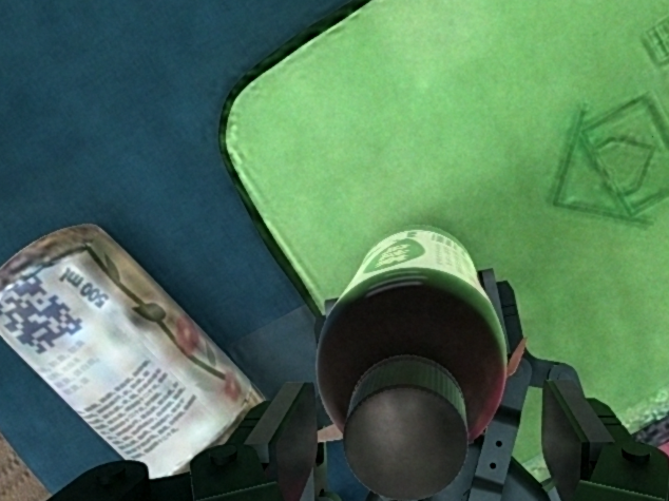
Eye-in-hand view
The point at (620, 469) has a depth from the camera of 9.3 cm.
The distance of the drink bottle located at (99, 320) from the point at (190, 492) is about 20.4 cm.
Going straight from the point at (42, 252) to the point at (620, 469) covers 27.7 cm.
